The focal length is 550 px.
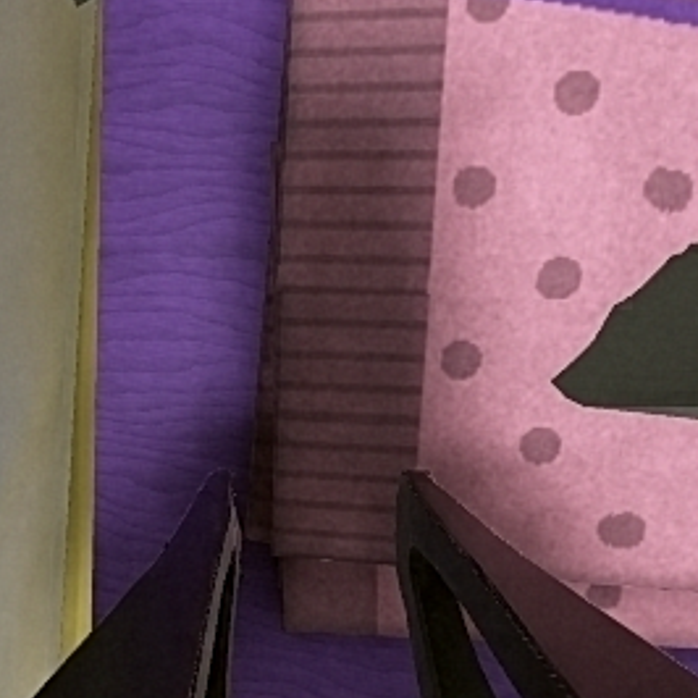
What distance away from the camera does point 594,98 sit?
124 millimetres

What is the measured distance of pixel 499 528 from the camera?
12.9 centimetres

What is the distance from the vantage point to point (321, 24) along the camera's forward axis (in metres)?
0.12

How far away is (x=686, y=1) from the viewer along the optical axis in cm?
12.5

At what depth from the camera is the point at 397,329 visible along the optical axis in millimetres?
124

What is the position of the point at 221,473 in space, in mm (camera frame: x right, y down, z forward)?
(-26, 24, 96)

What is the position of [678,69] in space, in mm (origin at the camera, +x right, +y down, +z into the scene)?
(57, -50, 125)

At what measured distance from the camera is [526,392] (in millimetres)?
126

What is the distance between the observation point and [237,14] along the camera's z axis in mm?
131

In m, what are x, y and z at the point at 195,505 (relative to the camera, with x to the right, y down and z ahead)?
(-0.027, 0.027, 0.083)

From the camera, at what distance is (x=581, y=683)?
0.06 metres

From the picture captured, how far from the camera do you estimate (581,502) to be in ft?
0.42
